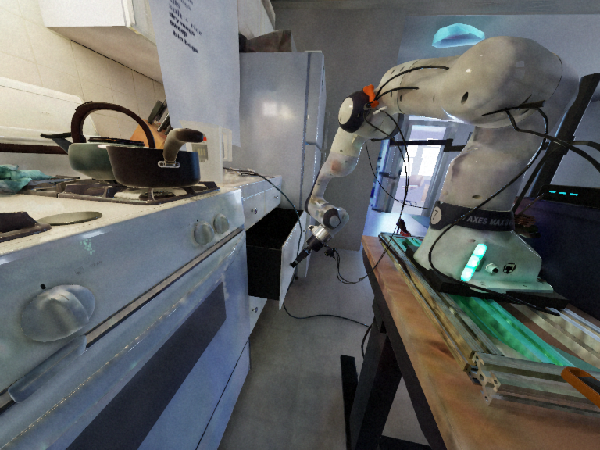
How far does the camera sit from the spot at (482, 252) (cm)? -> 33.1 cm
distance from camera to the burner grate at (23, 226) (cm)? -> 23.4 cm
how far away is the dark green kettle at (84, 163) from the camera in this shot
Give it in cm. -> 47.6 cm
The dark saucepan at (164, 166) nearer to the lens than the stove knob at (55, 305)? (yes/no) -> no
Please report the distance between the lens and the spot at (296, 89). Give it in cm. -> 121.1 cm
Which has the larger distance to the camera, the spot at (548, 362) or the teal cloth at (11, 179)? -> the teal cloth at (11, 179)
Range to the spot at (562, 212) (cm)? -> 42.6 cm
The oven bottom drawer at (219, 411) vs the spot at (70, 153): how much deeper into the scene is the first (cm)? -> 18.2 cm
